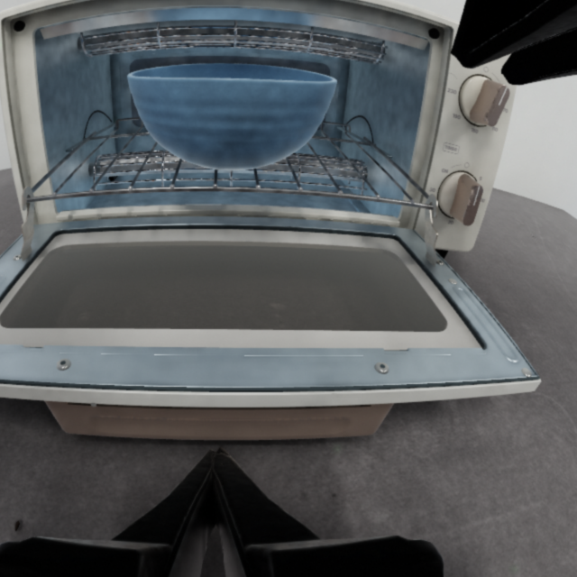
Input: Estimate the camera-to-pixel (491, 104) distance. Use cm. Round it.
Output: Close to 20 cm.
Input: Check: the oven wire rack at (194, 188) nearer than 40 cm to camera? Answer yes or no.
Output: Yes.
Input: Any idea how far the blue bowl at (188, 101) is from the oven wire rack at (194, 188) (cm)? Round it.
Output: Around 5 cm.
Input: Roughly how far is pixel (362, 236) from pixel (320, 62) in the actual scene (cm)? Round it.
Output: Close to 25 cm.
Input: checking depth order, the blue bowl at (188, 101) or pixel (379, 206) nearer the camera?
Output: Going with the blue bowl at (188, 101).
